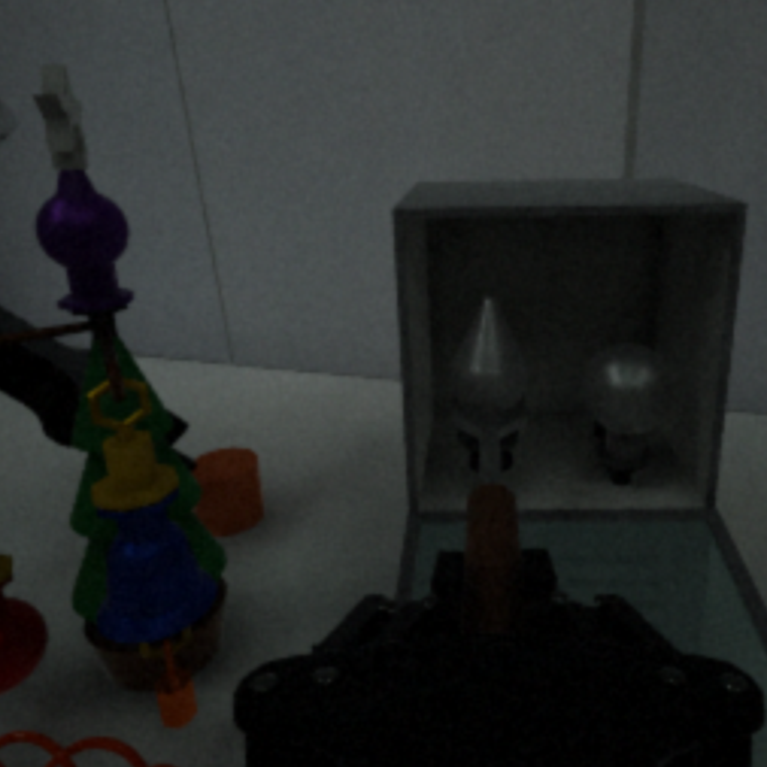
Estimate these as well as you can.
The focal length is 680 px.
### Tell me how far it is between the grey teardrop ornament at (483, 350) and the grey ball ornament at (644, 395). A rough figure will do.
~3 inches

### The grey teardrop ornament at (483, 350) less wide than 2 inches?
yes

